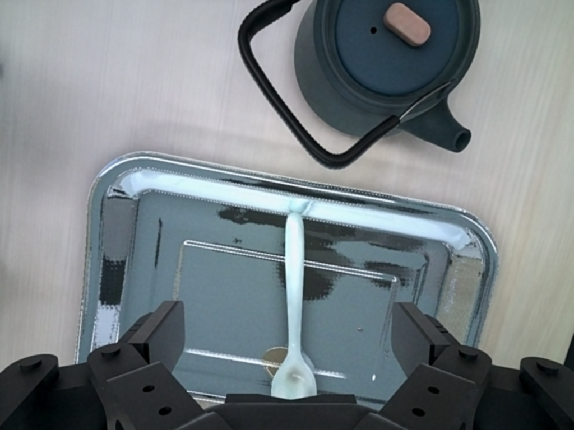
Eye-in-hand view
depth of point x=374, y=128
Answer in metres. 0.161 m
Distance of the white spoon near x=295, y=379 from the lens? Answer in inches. 9.8 in
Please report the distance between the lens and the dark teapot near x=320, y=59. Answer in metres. 0.169 m
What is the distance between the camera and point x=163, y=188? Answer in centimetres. 22.7 cm
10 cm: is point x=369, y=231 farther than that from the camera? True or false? True
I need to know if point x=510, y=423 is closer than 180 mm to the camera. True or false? True
